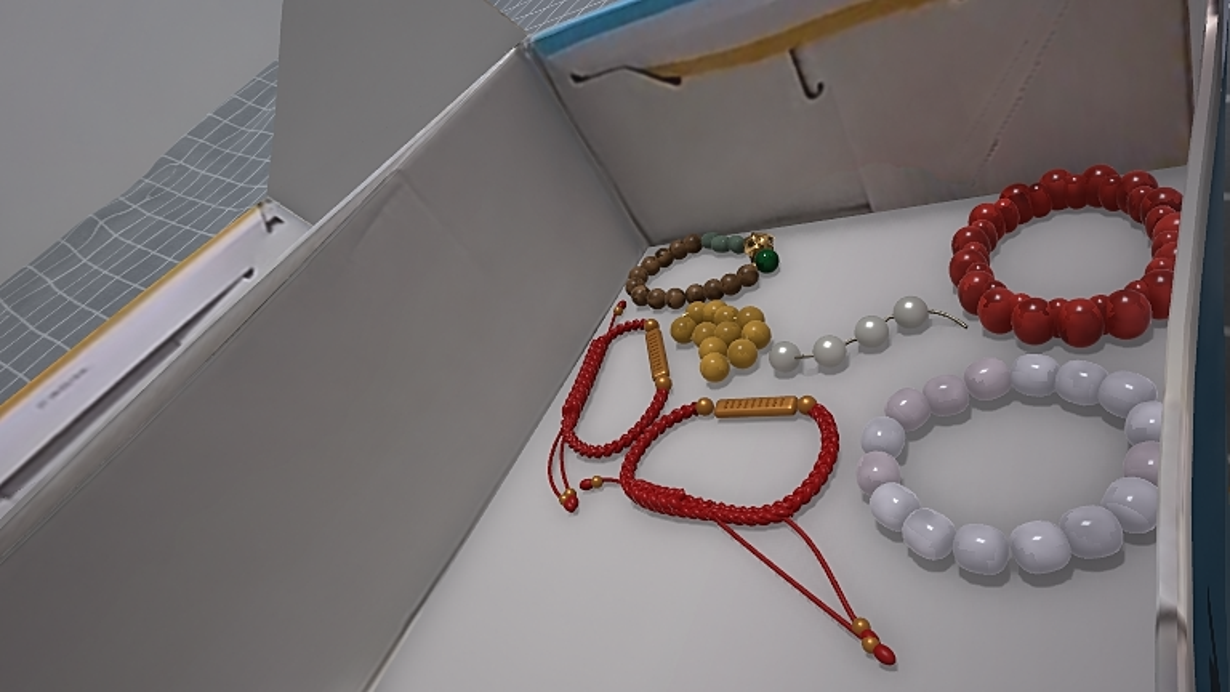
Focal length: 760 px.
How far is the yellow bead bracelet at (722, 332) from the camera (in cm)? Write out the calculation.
Physical span ≈ 2.8 cm
Edges: (698, 352), (755, 307)
Span in the image = √((755 - 698)² + (352 - 307)²) = 73 px
Depth = focal length × physical span / span in the image = 760 × 2.8 / 73 = 29.2 cm
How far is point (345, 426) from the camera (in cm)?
25.5
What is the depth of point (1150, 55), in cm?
24.1
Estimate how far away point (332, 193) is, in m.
0.495
